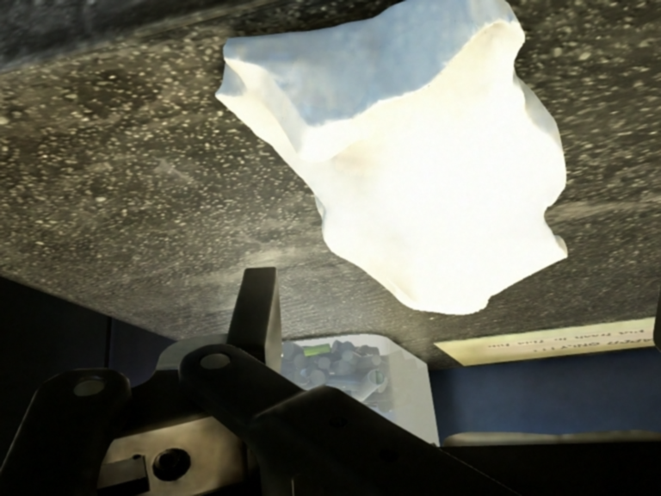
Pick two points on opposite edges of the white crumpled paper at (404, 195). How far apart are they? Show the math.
Physical span ≈ 9.1 cm
Endpoints: (367, 19), (429, 311)
Span in pixels = √((429 - 367)² + (311 - 19)²) = 299 px
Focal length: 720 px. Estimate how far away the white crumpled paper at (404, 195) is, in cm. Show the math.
Depth = focal length × physical span / span in pixels = 720 × 9.1 / 299 = 21.9 cm
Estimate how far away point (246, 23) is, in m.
0.217
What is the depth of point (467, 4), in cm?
19.2
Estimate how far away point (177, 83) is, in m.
0.245
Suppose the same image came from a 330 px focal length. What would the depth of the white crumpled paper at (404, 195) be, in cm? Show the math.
Depth = focal length × physical span / span in pixels = 330 × 9.1 / 299 = 10.0 cm
